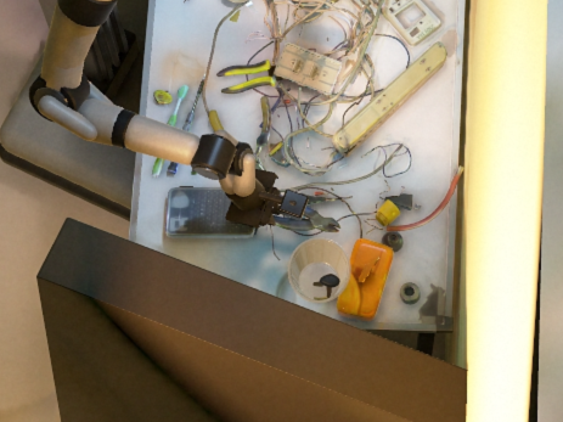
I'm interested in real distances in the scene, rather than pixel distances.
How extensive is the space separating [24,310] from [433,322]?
1152 mm

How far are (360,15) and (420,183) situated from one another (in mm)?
337

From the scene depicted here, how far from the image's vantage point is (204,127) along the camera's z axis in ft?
12.460

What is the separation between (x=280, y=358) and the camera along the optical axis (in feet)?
10.516

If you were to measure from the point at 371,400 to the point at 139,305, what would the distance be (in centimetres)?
39.1

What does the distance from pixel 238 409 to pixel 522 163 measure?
4.581 ft

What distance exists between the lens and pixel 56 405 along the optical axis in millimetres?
4414

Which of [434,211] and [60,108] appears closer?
[60,108]

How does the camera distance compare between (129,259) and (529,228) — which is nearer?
(529,228)

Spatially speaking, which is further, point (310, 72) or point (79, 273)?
point (310, 72)

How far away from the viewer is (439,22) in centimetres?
382.5

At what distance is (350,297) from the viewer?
3.649 meters

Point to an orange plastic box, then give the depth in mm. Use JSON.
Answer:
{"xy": [376, 273], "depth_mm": 3660}

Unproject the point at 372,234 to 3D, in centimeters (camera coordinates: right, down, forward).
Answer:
(16.4, 4.1, 372.5)

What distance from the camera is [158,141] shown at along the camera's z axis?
3.453 metres

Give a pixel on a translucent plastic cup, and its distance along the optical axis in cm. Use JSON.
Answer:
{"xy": [303, 270], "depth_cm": 370.7}

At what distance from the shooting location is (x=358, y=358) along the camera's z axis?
3209mm

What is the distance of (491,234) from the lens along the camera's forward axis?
2654 millimetres

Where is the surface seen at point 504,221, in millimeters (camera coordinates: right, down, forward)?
(256, 13, 2386)

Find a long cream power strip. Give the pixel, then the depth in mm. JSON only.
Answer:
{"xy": [367, 116], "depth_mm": 3740}
